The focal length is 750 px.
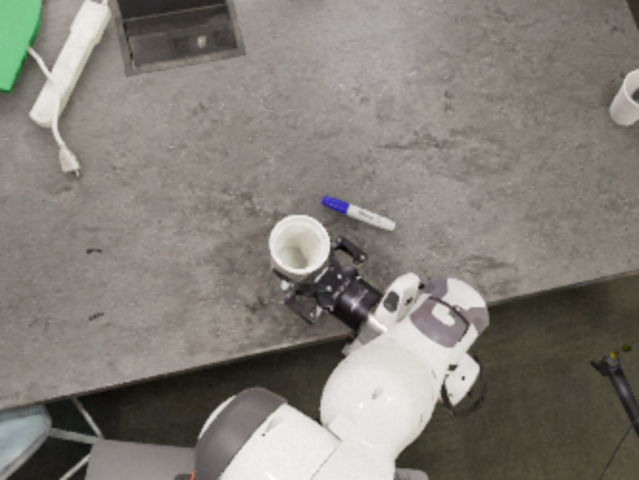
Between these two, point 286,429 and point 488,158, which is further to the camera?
point 488,158

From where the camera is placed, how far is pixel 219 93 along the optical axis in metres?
1.42

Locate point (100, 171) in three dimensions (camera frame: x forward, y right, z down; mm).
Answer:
(1366, -388, -121)

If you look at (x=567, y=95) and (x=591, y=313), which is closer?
(x=567, y=95)

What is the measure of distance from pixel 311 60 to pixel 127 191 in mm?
426

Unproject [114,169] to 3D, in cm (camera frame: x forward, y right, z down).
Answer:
(136.8, -36.5, -12.5)

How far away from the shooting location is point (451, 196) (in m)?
1.38

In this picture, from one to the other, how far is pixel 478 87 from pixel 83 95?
742mm

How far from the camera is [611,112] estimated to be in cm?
143.8

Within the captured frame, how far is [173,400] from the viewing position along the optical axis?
7.215ft

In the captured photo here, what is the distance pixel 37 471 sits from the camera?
212.5 centimetres

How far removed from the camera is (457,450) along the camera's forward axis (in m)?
2.18

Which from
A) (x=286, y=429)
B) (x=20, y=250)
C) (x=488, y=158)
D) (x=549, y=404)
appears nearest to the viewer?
(x=286, y=429)

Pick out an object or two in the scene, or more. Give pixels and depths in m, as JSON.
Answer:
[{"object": "paper cup", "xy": [309, 246], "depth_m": 1.218}, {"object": "small white cup", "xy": [624, 102], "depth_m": 1.374}]

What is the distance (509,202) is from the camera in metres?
1.38

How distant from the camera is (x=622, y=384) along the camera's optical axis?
115.3cm

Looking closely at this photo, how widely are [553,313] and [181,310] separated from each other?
141.9cm

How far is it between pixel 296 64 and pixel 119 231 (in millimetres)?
457
